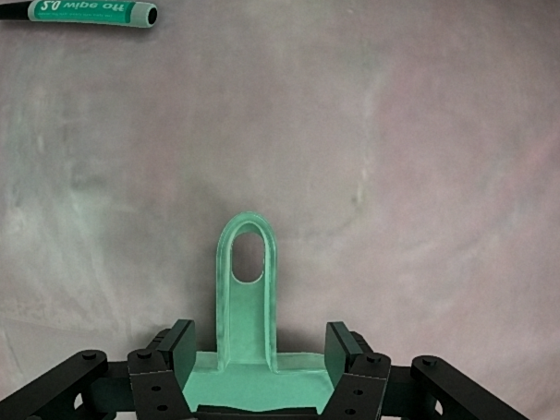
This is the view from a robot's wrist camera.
**The spot at (84,354) — depth? (in inches) Tell me briefly.**
Estimated at 3.5 inches.

**farther from camera: the marker pen near (145,18) or the spot at (225,242)? Tell me briefly.**
the marker pen near (145,18)

**Say the depth of the spot at (286,412). (in inches) Answer in a sentence.**
I'd say 2.9 inches.

**The spot at (286,412) and the marker pen near (145,18): distance? (in inches) Tell me briefly.**
8.1 inches or so.

**the depth at the spot at (42,391)? (in inches) Tell me briefly.**
Looks like 2.5 inches.

**What's the distance to the spot at (34,419) from the camera position? (in inches) Answer in a sentence.**
I'd say 2.1 inches.

